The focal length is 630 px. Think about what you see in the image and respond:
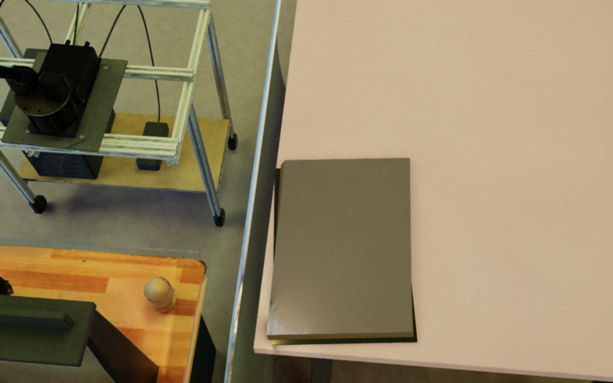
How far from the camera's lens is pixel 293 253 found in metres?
0.98

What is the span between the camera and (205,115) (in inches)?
78.68

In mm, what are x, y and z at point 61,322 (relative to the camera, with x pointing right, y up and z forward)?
(-274, -146, 709)

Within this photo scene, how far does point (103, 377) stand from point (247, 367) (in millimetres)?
360

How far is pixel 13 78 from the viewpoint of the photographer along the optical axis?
104.5cm

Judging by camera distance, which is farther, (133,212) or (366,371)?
(133,212)

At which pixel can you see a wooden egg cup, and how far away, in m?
[163, 308], 1.111 m

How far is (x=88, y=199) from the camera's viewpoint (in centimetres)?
184.9

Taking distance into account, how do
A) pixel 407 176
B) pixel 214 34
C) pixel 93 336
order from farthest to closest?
1. pixel 214 34
2. pixel 407 176
3. pixel 93 336

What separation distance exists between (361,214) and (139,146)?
475mm

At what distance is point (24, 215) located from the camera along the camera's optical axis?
5.983 ft

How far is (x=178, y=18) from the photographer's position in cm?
220.9

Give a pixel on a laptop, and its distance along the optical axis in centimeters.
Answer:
[334, 264], 96.6 centimeters

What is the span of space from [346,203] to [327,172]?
6.6 cm

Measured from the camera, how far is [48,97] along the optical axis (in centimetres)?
113.7

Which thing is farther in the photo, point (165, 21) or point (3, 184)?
point (165, 21)

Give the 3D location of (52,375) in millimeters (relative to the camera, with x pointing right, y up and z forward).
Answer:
(-385, -279, 959)

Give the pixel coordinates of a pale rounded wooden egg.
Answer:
(155, 288)

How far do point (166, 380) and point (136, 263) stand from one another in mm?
227

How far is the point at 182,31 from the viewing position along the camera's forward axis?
7.149 ft
